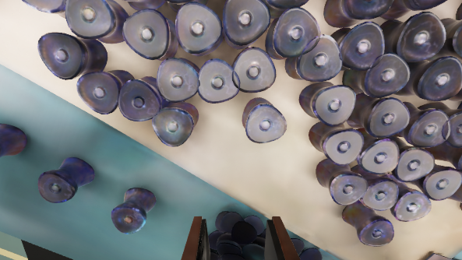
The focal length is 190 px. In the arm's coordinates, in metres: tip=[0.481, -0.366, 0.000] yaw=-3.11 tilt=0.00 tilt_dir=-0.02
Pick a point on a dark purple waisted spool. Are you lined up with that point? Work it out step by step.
Dark purple waisted spool: pixel (70, 177)
Spot straight below the gripper: (233, 192)
Offset right in the image ≈ -0.105 m
Offset up in the image ≈ 0.021 m
Image right, in the arm's axes = (cos(yaw), sin(yaw)) = (cos(-3.11), sin(-3.11)) = (-1.000, -0.032)
Image up, in the arm's axes = (-sin(yaw), cos(yaw)) = (0.032, -1.000)
Move = offset right × image right + offset up × image up = -0.105 × (-1.000, -0.032) + 0.021 × (0.032, -1.000) = (0.106, -0.018) m
New position = tip + move = (0.481, -0.366) + (0.106, -0.018) = (0.587, -0.384) m
Distance to move = √(0.106² + (-0.018)²) = 0.108 m
Lined up (within 0.02 m)? 0.108 ≥ 0.02, so no
